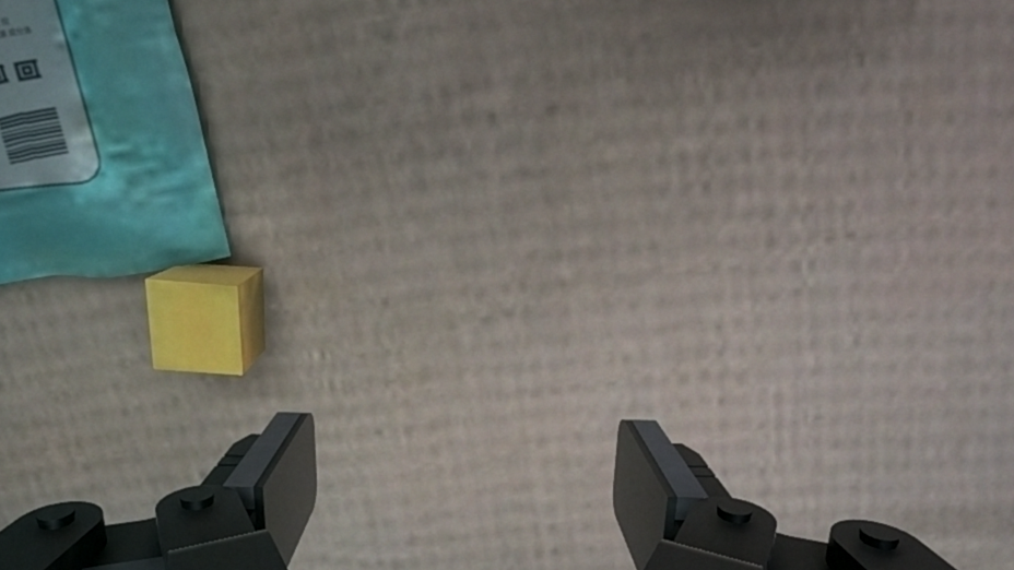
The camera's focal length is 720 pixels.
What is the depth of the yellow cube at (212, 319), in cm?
28.6
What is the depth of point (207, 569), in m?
0.083
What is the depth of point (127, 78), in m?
0.262
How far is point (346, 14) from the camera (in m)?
0.268
